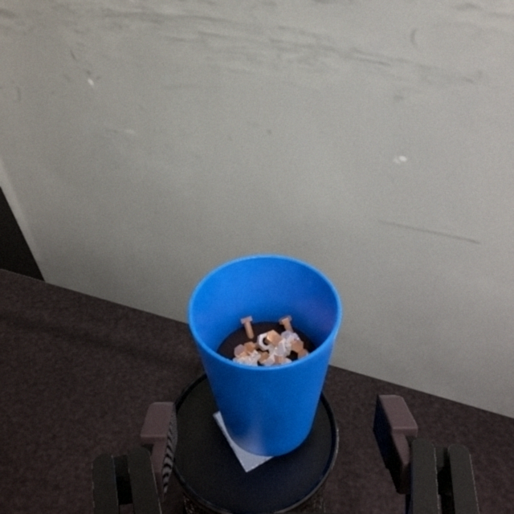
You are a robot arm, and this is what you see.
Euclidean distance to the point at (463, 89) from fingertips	41.3 cm
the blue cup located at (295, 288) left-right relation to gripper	right
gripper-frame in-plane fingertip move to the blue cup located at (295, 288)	right by 1.2 cm / up by 2.3 cm
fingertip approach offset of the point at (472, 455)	10.9 cm
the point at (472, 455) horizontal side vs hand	right
